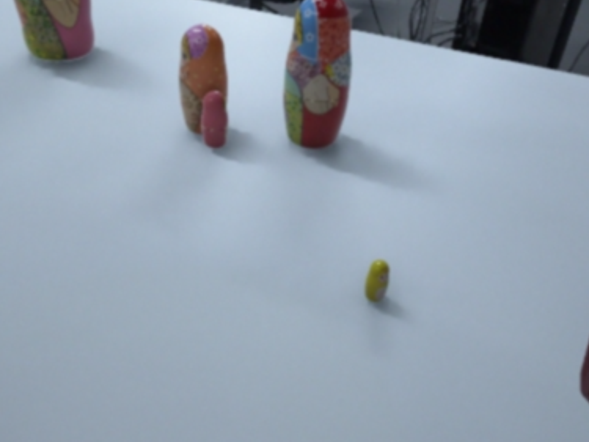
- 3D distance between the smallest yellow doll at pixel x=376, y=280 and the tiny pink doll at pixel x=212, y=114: 0.212 metres
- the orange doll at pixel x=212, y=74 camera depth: 0.481 metres
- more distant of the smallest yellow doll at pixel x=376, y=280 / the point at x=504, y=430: the smallest yellow doll at pixel x=376, y=280
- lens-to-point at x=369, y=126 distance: 0.550 metres
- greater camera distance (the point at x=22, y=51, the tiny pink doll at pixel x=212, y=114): the point at x=22, y=51
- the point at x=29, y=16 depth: 0.592 metres
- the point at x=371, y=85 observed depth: 0.627 metres
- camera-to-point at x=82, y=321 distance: 0.333 metres
